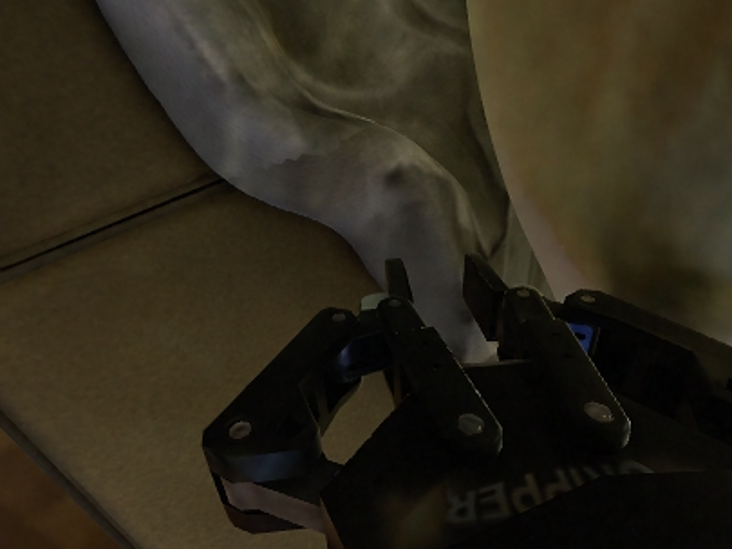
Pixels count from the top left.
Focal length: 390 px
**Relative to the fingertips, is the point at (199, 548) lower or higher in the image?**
The point at (199, 548) is lower in the image.

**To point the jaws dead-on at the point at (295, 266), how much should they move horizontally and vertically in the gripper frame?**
Go 7.7 cm left and 4.1 cm down.

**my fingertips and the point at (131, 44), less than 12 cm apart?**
no

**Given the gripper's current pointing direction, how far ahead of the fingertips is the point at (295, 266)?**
Something like 10.9 cm.

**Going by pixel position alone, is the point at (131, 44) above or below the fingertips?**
In the picture, the point at (131, 44) is above the fingertips.

